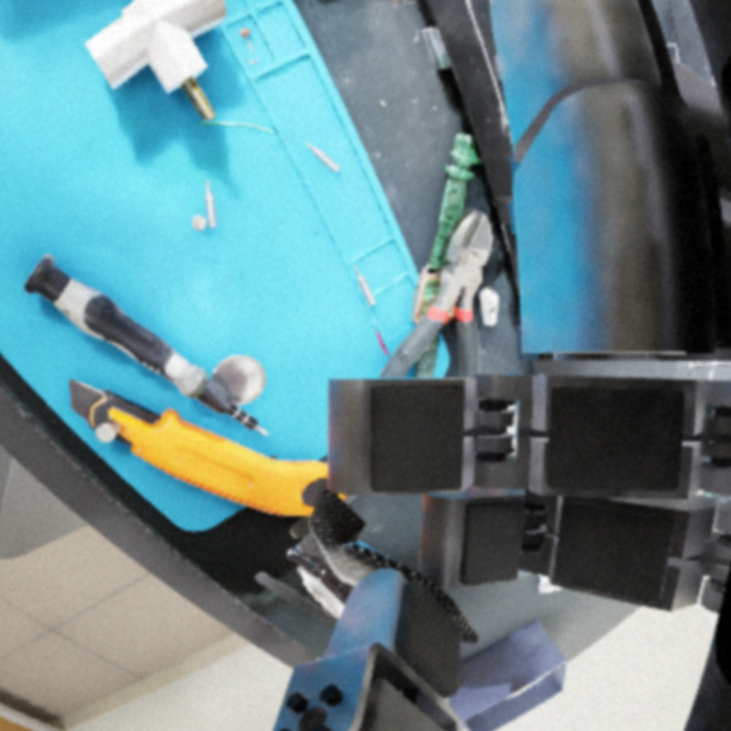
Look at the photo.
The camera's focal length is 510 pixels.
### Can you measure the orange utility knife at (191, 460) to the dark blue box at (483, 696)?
Roughly 47.3 centimetres

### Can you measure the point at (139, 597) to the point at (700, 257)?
Roughly 156.0 centimetres

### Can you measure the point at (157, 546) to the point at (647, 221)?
Roughly 47.5 centimetres

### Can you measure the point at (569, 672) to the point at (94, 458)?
Roughly 127.4 centimetres

